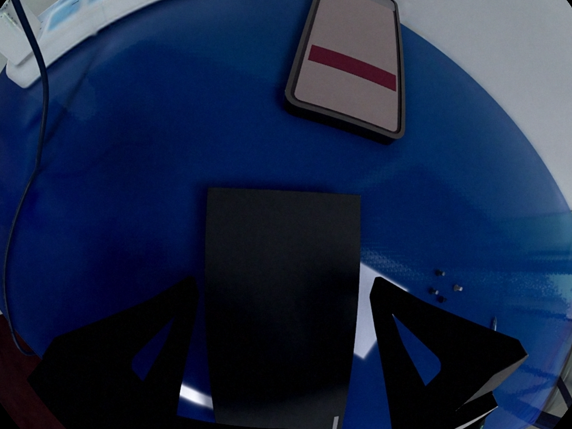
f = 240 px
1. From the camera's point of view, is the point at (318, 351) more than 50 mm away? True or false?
true
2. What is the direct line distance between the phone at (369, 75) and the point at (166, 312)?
168 mm
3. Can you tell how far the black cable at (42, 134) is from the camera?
78 mm
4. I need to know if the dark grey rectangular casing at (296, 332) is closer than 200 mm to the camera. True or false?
true
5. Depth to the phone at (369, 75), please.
129 mm
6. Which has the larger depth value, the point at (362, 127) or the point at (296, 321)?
the point at (362, 127)
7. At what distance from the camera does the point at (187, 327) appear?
97 mm
